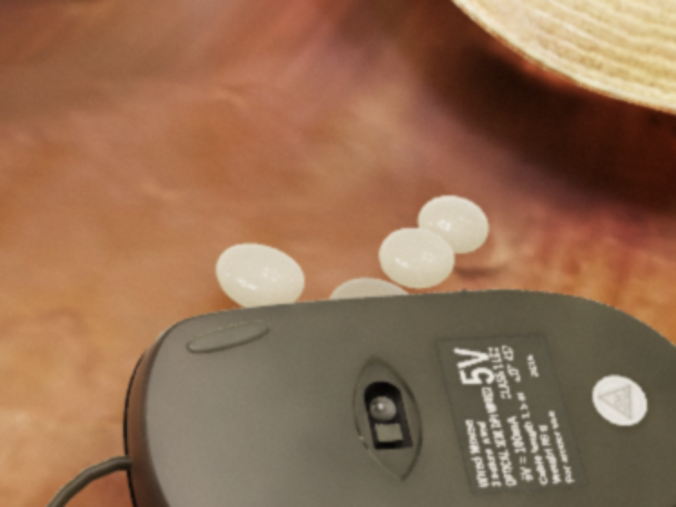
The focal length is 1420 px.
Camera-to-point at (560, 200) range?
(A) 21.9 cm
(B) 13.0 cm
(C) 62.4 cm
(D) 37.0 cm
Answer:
D
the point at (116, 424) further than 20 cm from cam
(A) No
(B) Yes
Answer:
B
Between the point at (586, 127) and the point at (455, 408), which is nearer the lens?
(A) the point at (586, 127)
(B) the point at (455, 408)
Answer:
B
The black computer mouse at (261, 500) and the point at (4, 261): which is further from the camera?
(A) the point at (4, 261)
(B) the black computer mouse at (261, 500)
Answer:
A
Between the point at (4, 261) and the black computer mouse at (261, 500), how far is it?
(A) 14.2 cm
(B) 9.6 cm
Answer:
B
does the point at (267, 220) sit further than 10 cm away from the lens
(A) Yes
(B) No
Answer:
A
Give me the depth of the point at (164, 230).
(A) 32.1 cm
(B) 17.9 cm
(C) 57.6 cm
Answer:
A
